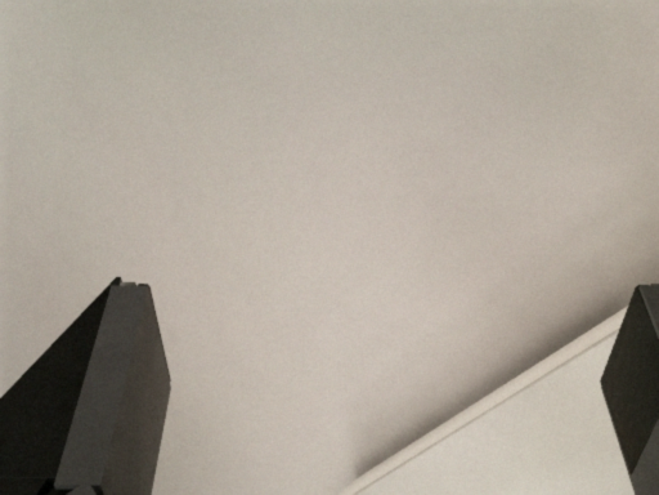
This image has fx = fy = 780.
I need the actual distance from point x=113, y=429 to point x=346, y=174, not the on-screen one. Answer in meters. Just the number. 0.24
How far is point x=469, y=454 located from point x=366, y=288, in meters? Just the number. 0.09
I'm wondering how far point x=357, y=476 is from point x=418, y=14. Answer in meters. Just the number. 0.21
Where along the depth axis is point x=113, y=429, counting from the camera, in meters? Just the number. 0.11
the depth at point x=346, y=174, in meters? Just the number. 0.34
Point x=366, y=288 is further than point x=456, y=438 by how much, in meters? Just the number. 0.06
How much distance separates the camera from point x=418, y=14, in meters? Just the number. 0.32
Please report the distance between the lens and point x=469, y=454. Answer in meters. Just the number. 0.28
